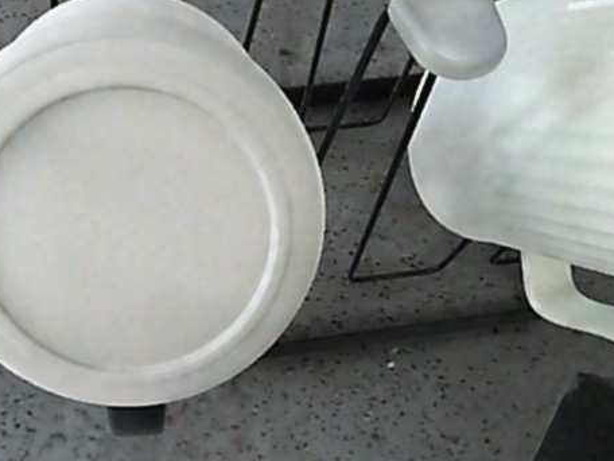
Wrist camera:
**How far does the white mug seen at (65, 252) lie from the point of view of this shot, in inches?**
I'd estimate 5.2 inches.

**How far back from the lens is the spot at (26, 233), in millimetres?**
129 millimetres from the camera.

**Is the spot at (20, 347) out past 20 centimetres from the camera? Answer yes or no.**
no

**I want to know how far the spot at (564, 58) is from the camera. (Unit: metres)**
About 0.188 metres.

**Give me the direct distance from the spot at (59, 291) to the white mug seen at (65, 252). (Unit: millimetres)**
Roughly 9 millimetres.

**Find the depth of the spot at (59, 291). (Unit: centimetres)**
It's about 13.5 centimetres away.

